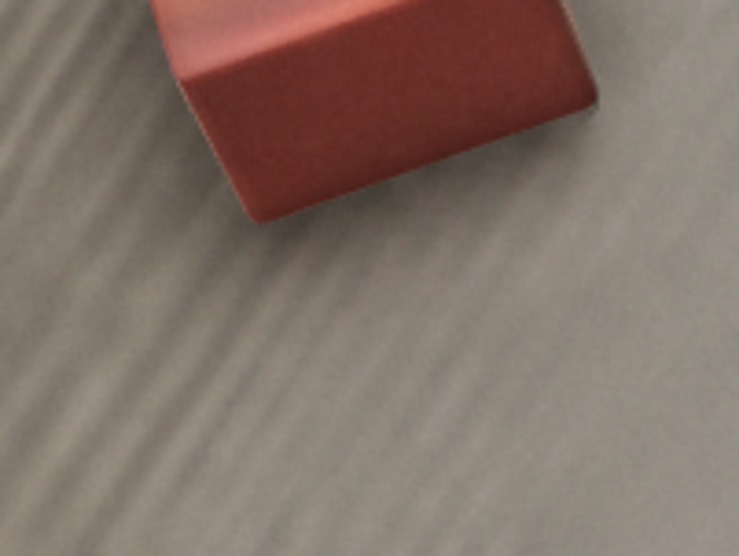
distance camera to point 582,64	0.64 m
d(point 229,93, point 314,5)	0.01 m
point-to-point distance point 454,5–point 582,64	0.02 m
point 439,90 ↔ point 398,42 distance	0.01 m
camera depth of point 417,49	0.63 m
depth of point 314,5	0.63 m
